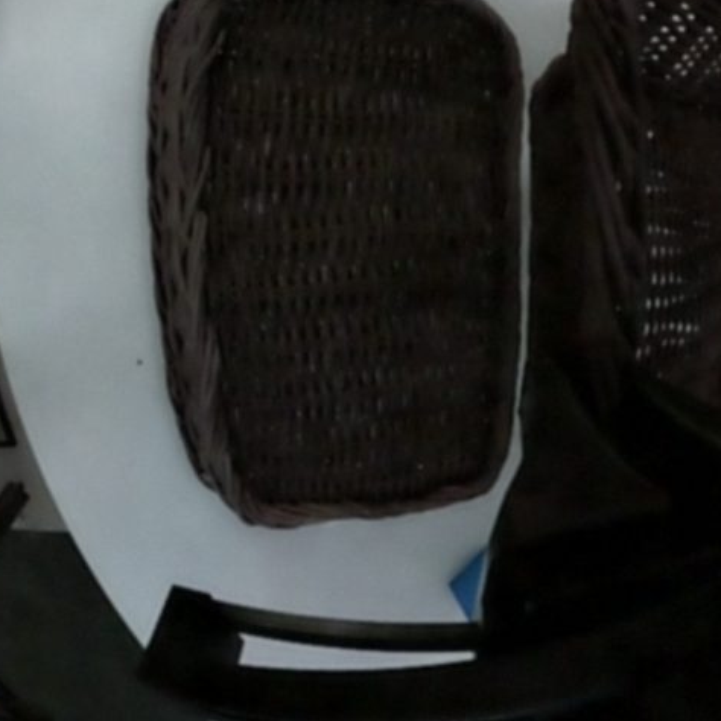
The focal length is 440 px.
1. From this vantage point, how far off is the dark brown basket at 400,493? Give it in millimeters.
206
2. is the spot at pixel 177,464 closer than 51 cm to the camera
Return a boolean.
True
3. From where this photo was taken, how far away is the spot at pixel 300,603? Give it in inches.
11.9
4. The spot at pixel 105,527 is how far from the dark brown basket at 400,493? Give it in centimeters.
20.4
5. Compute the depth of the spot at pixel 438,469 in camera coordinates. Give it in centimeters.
21.1
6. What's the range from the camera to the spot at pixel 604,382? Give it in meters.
0.090
